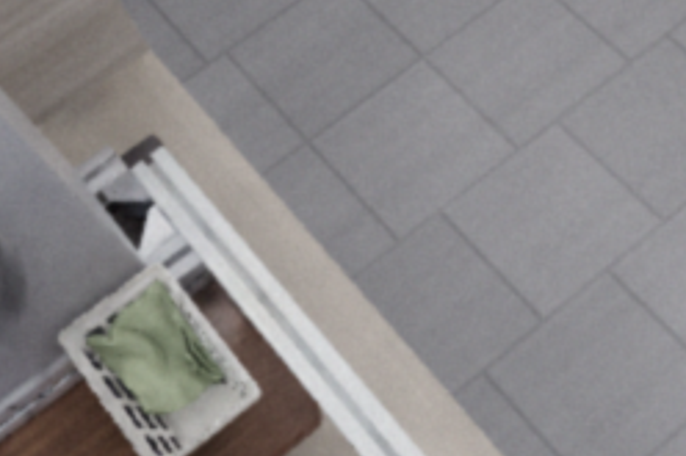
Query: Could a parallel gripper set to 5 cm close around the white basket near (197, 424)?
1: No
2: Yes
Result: 1
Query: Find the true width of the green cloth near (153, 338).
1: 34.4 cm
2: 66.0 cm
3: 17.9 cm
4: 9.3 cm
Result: 4
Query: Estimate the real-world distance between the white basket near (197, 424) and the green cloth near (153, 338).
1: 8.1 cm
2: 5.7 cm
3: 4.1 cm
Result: 1
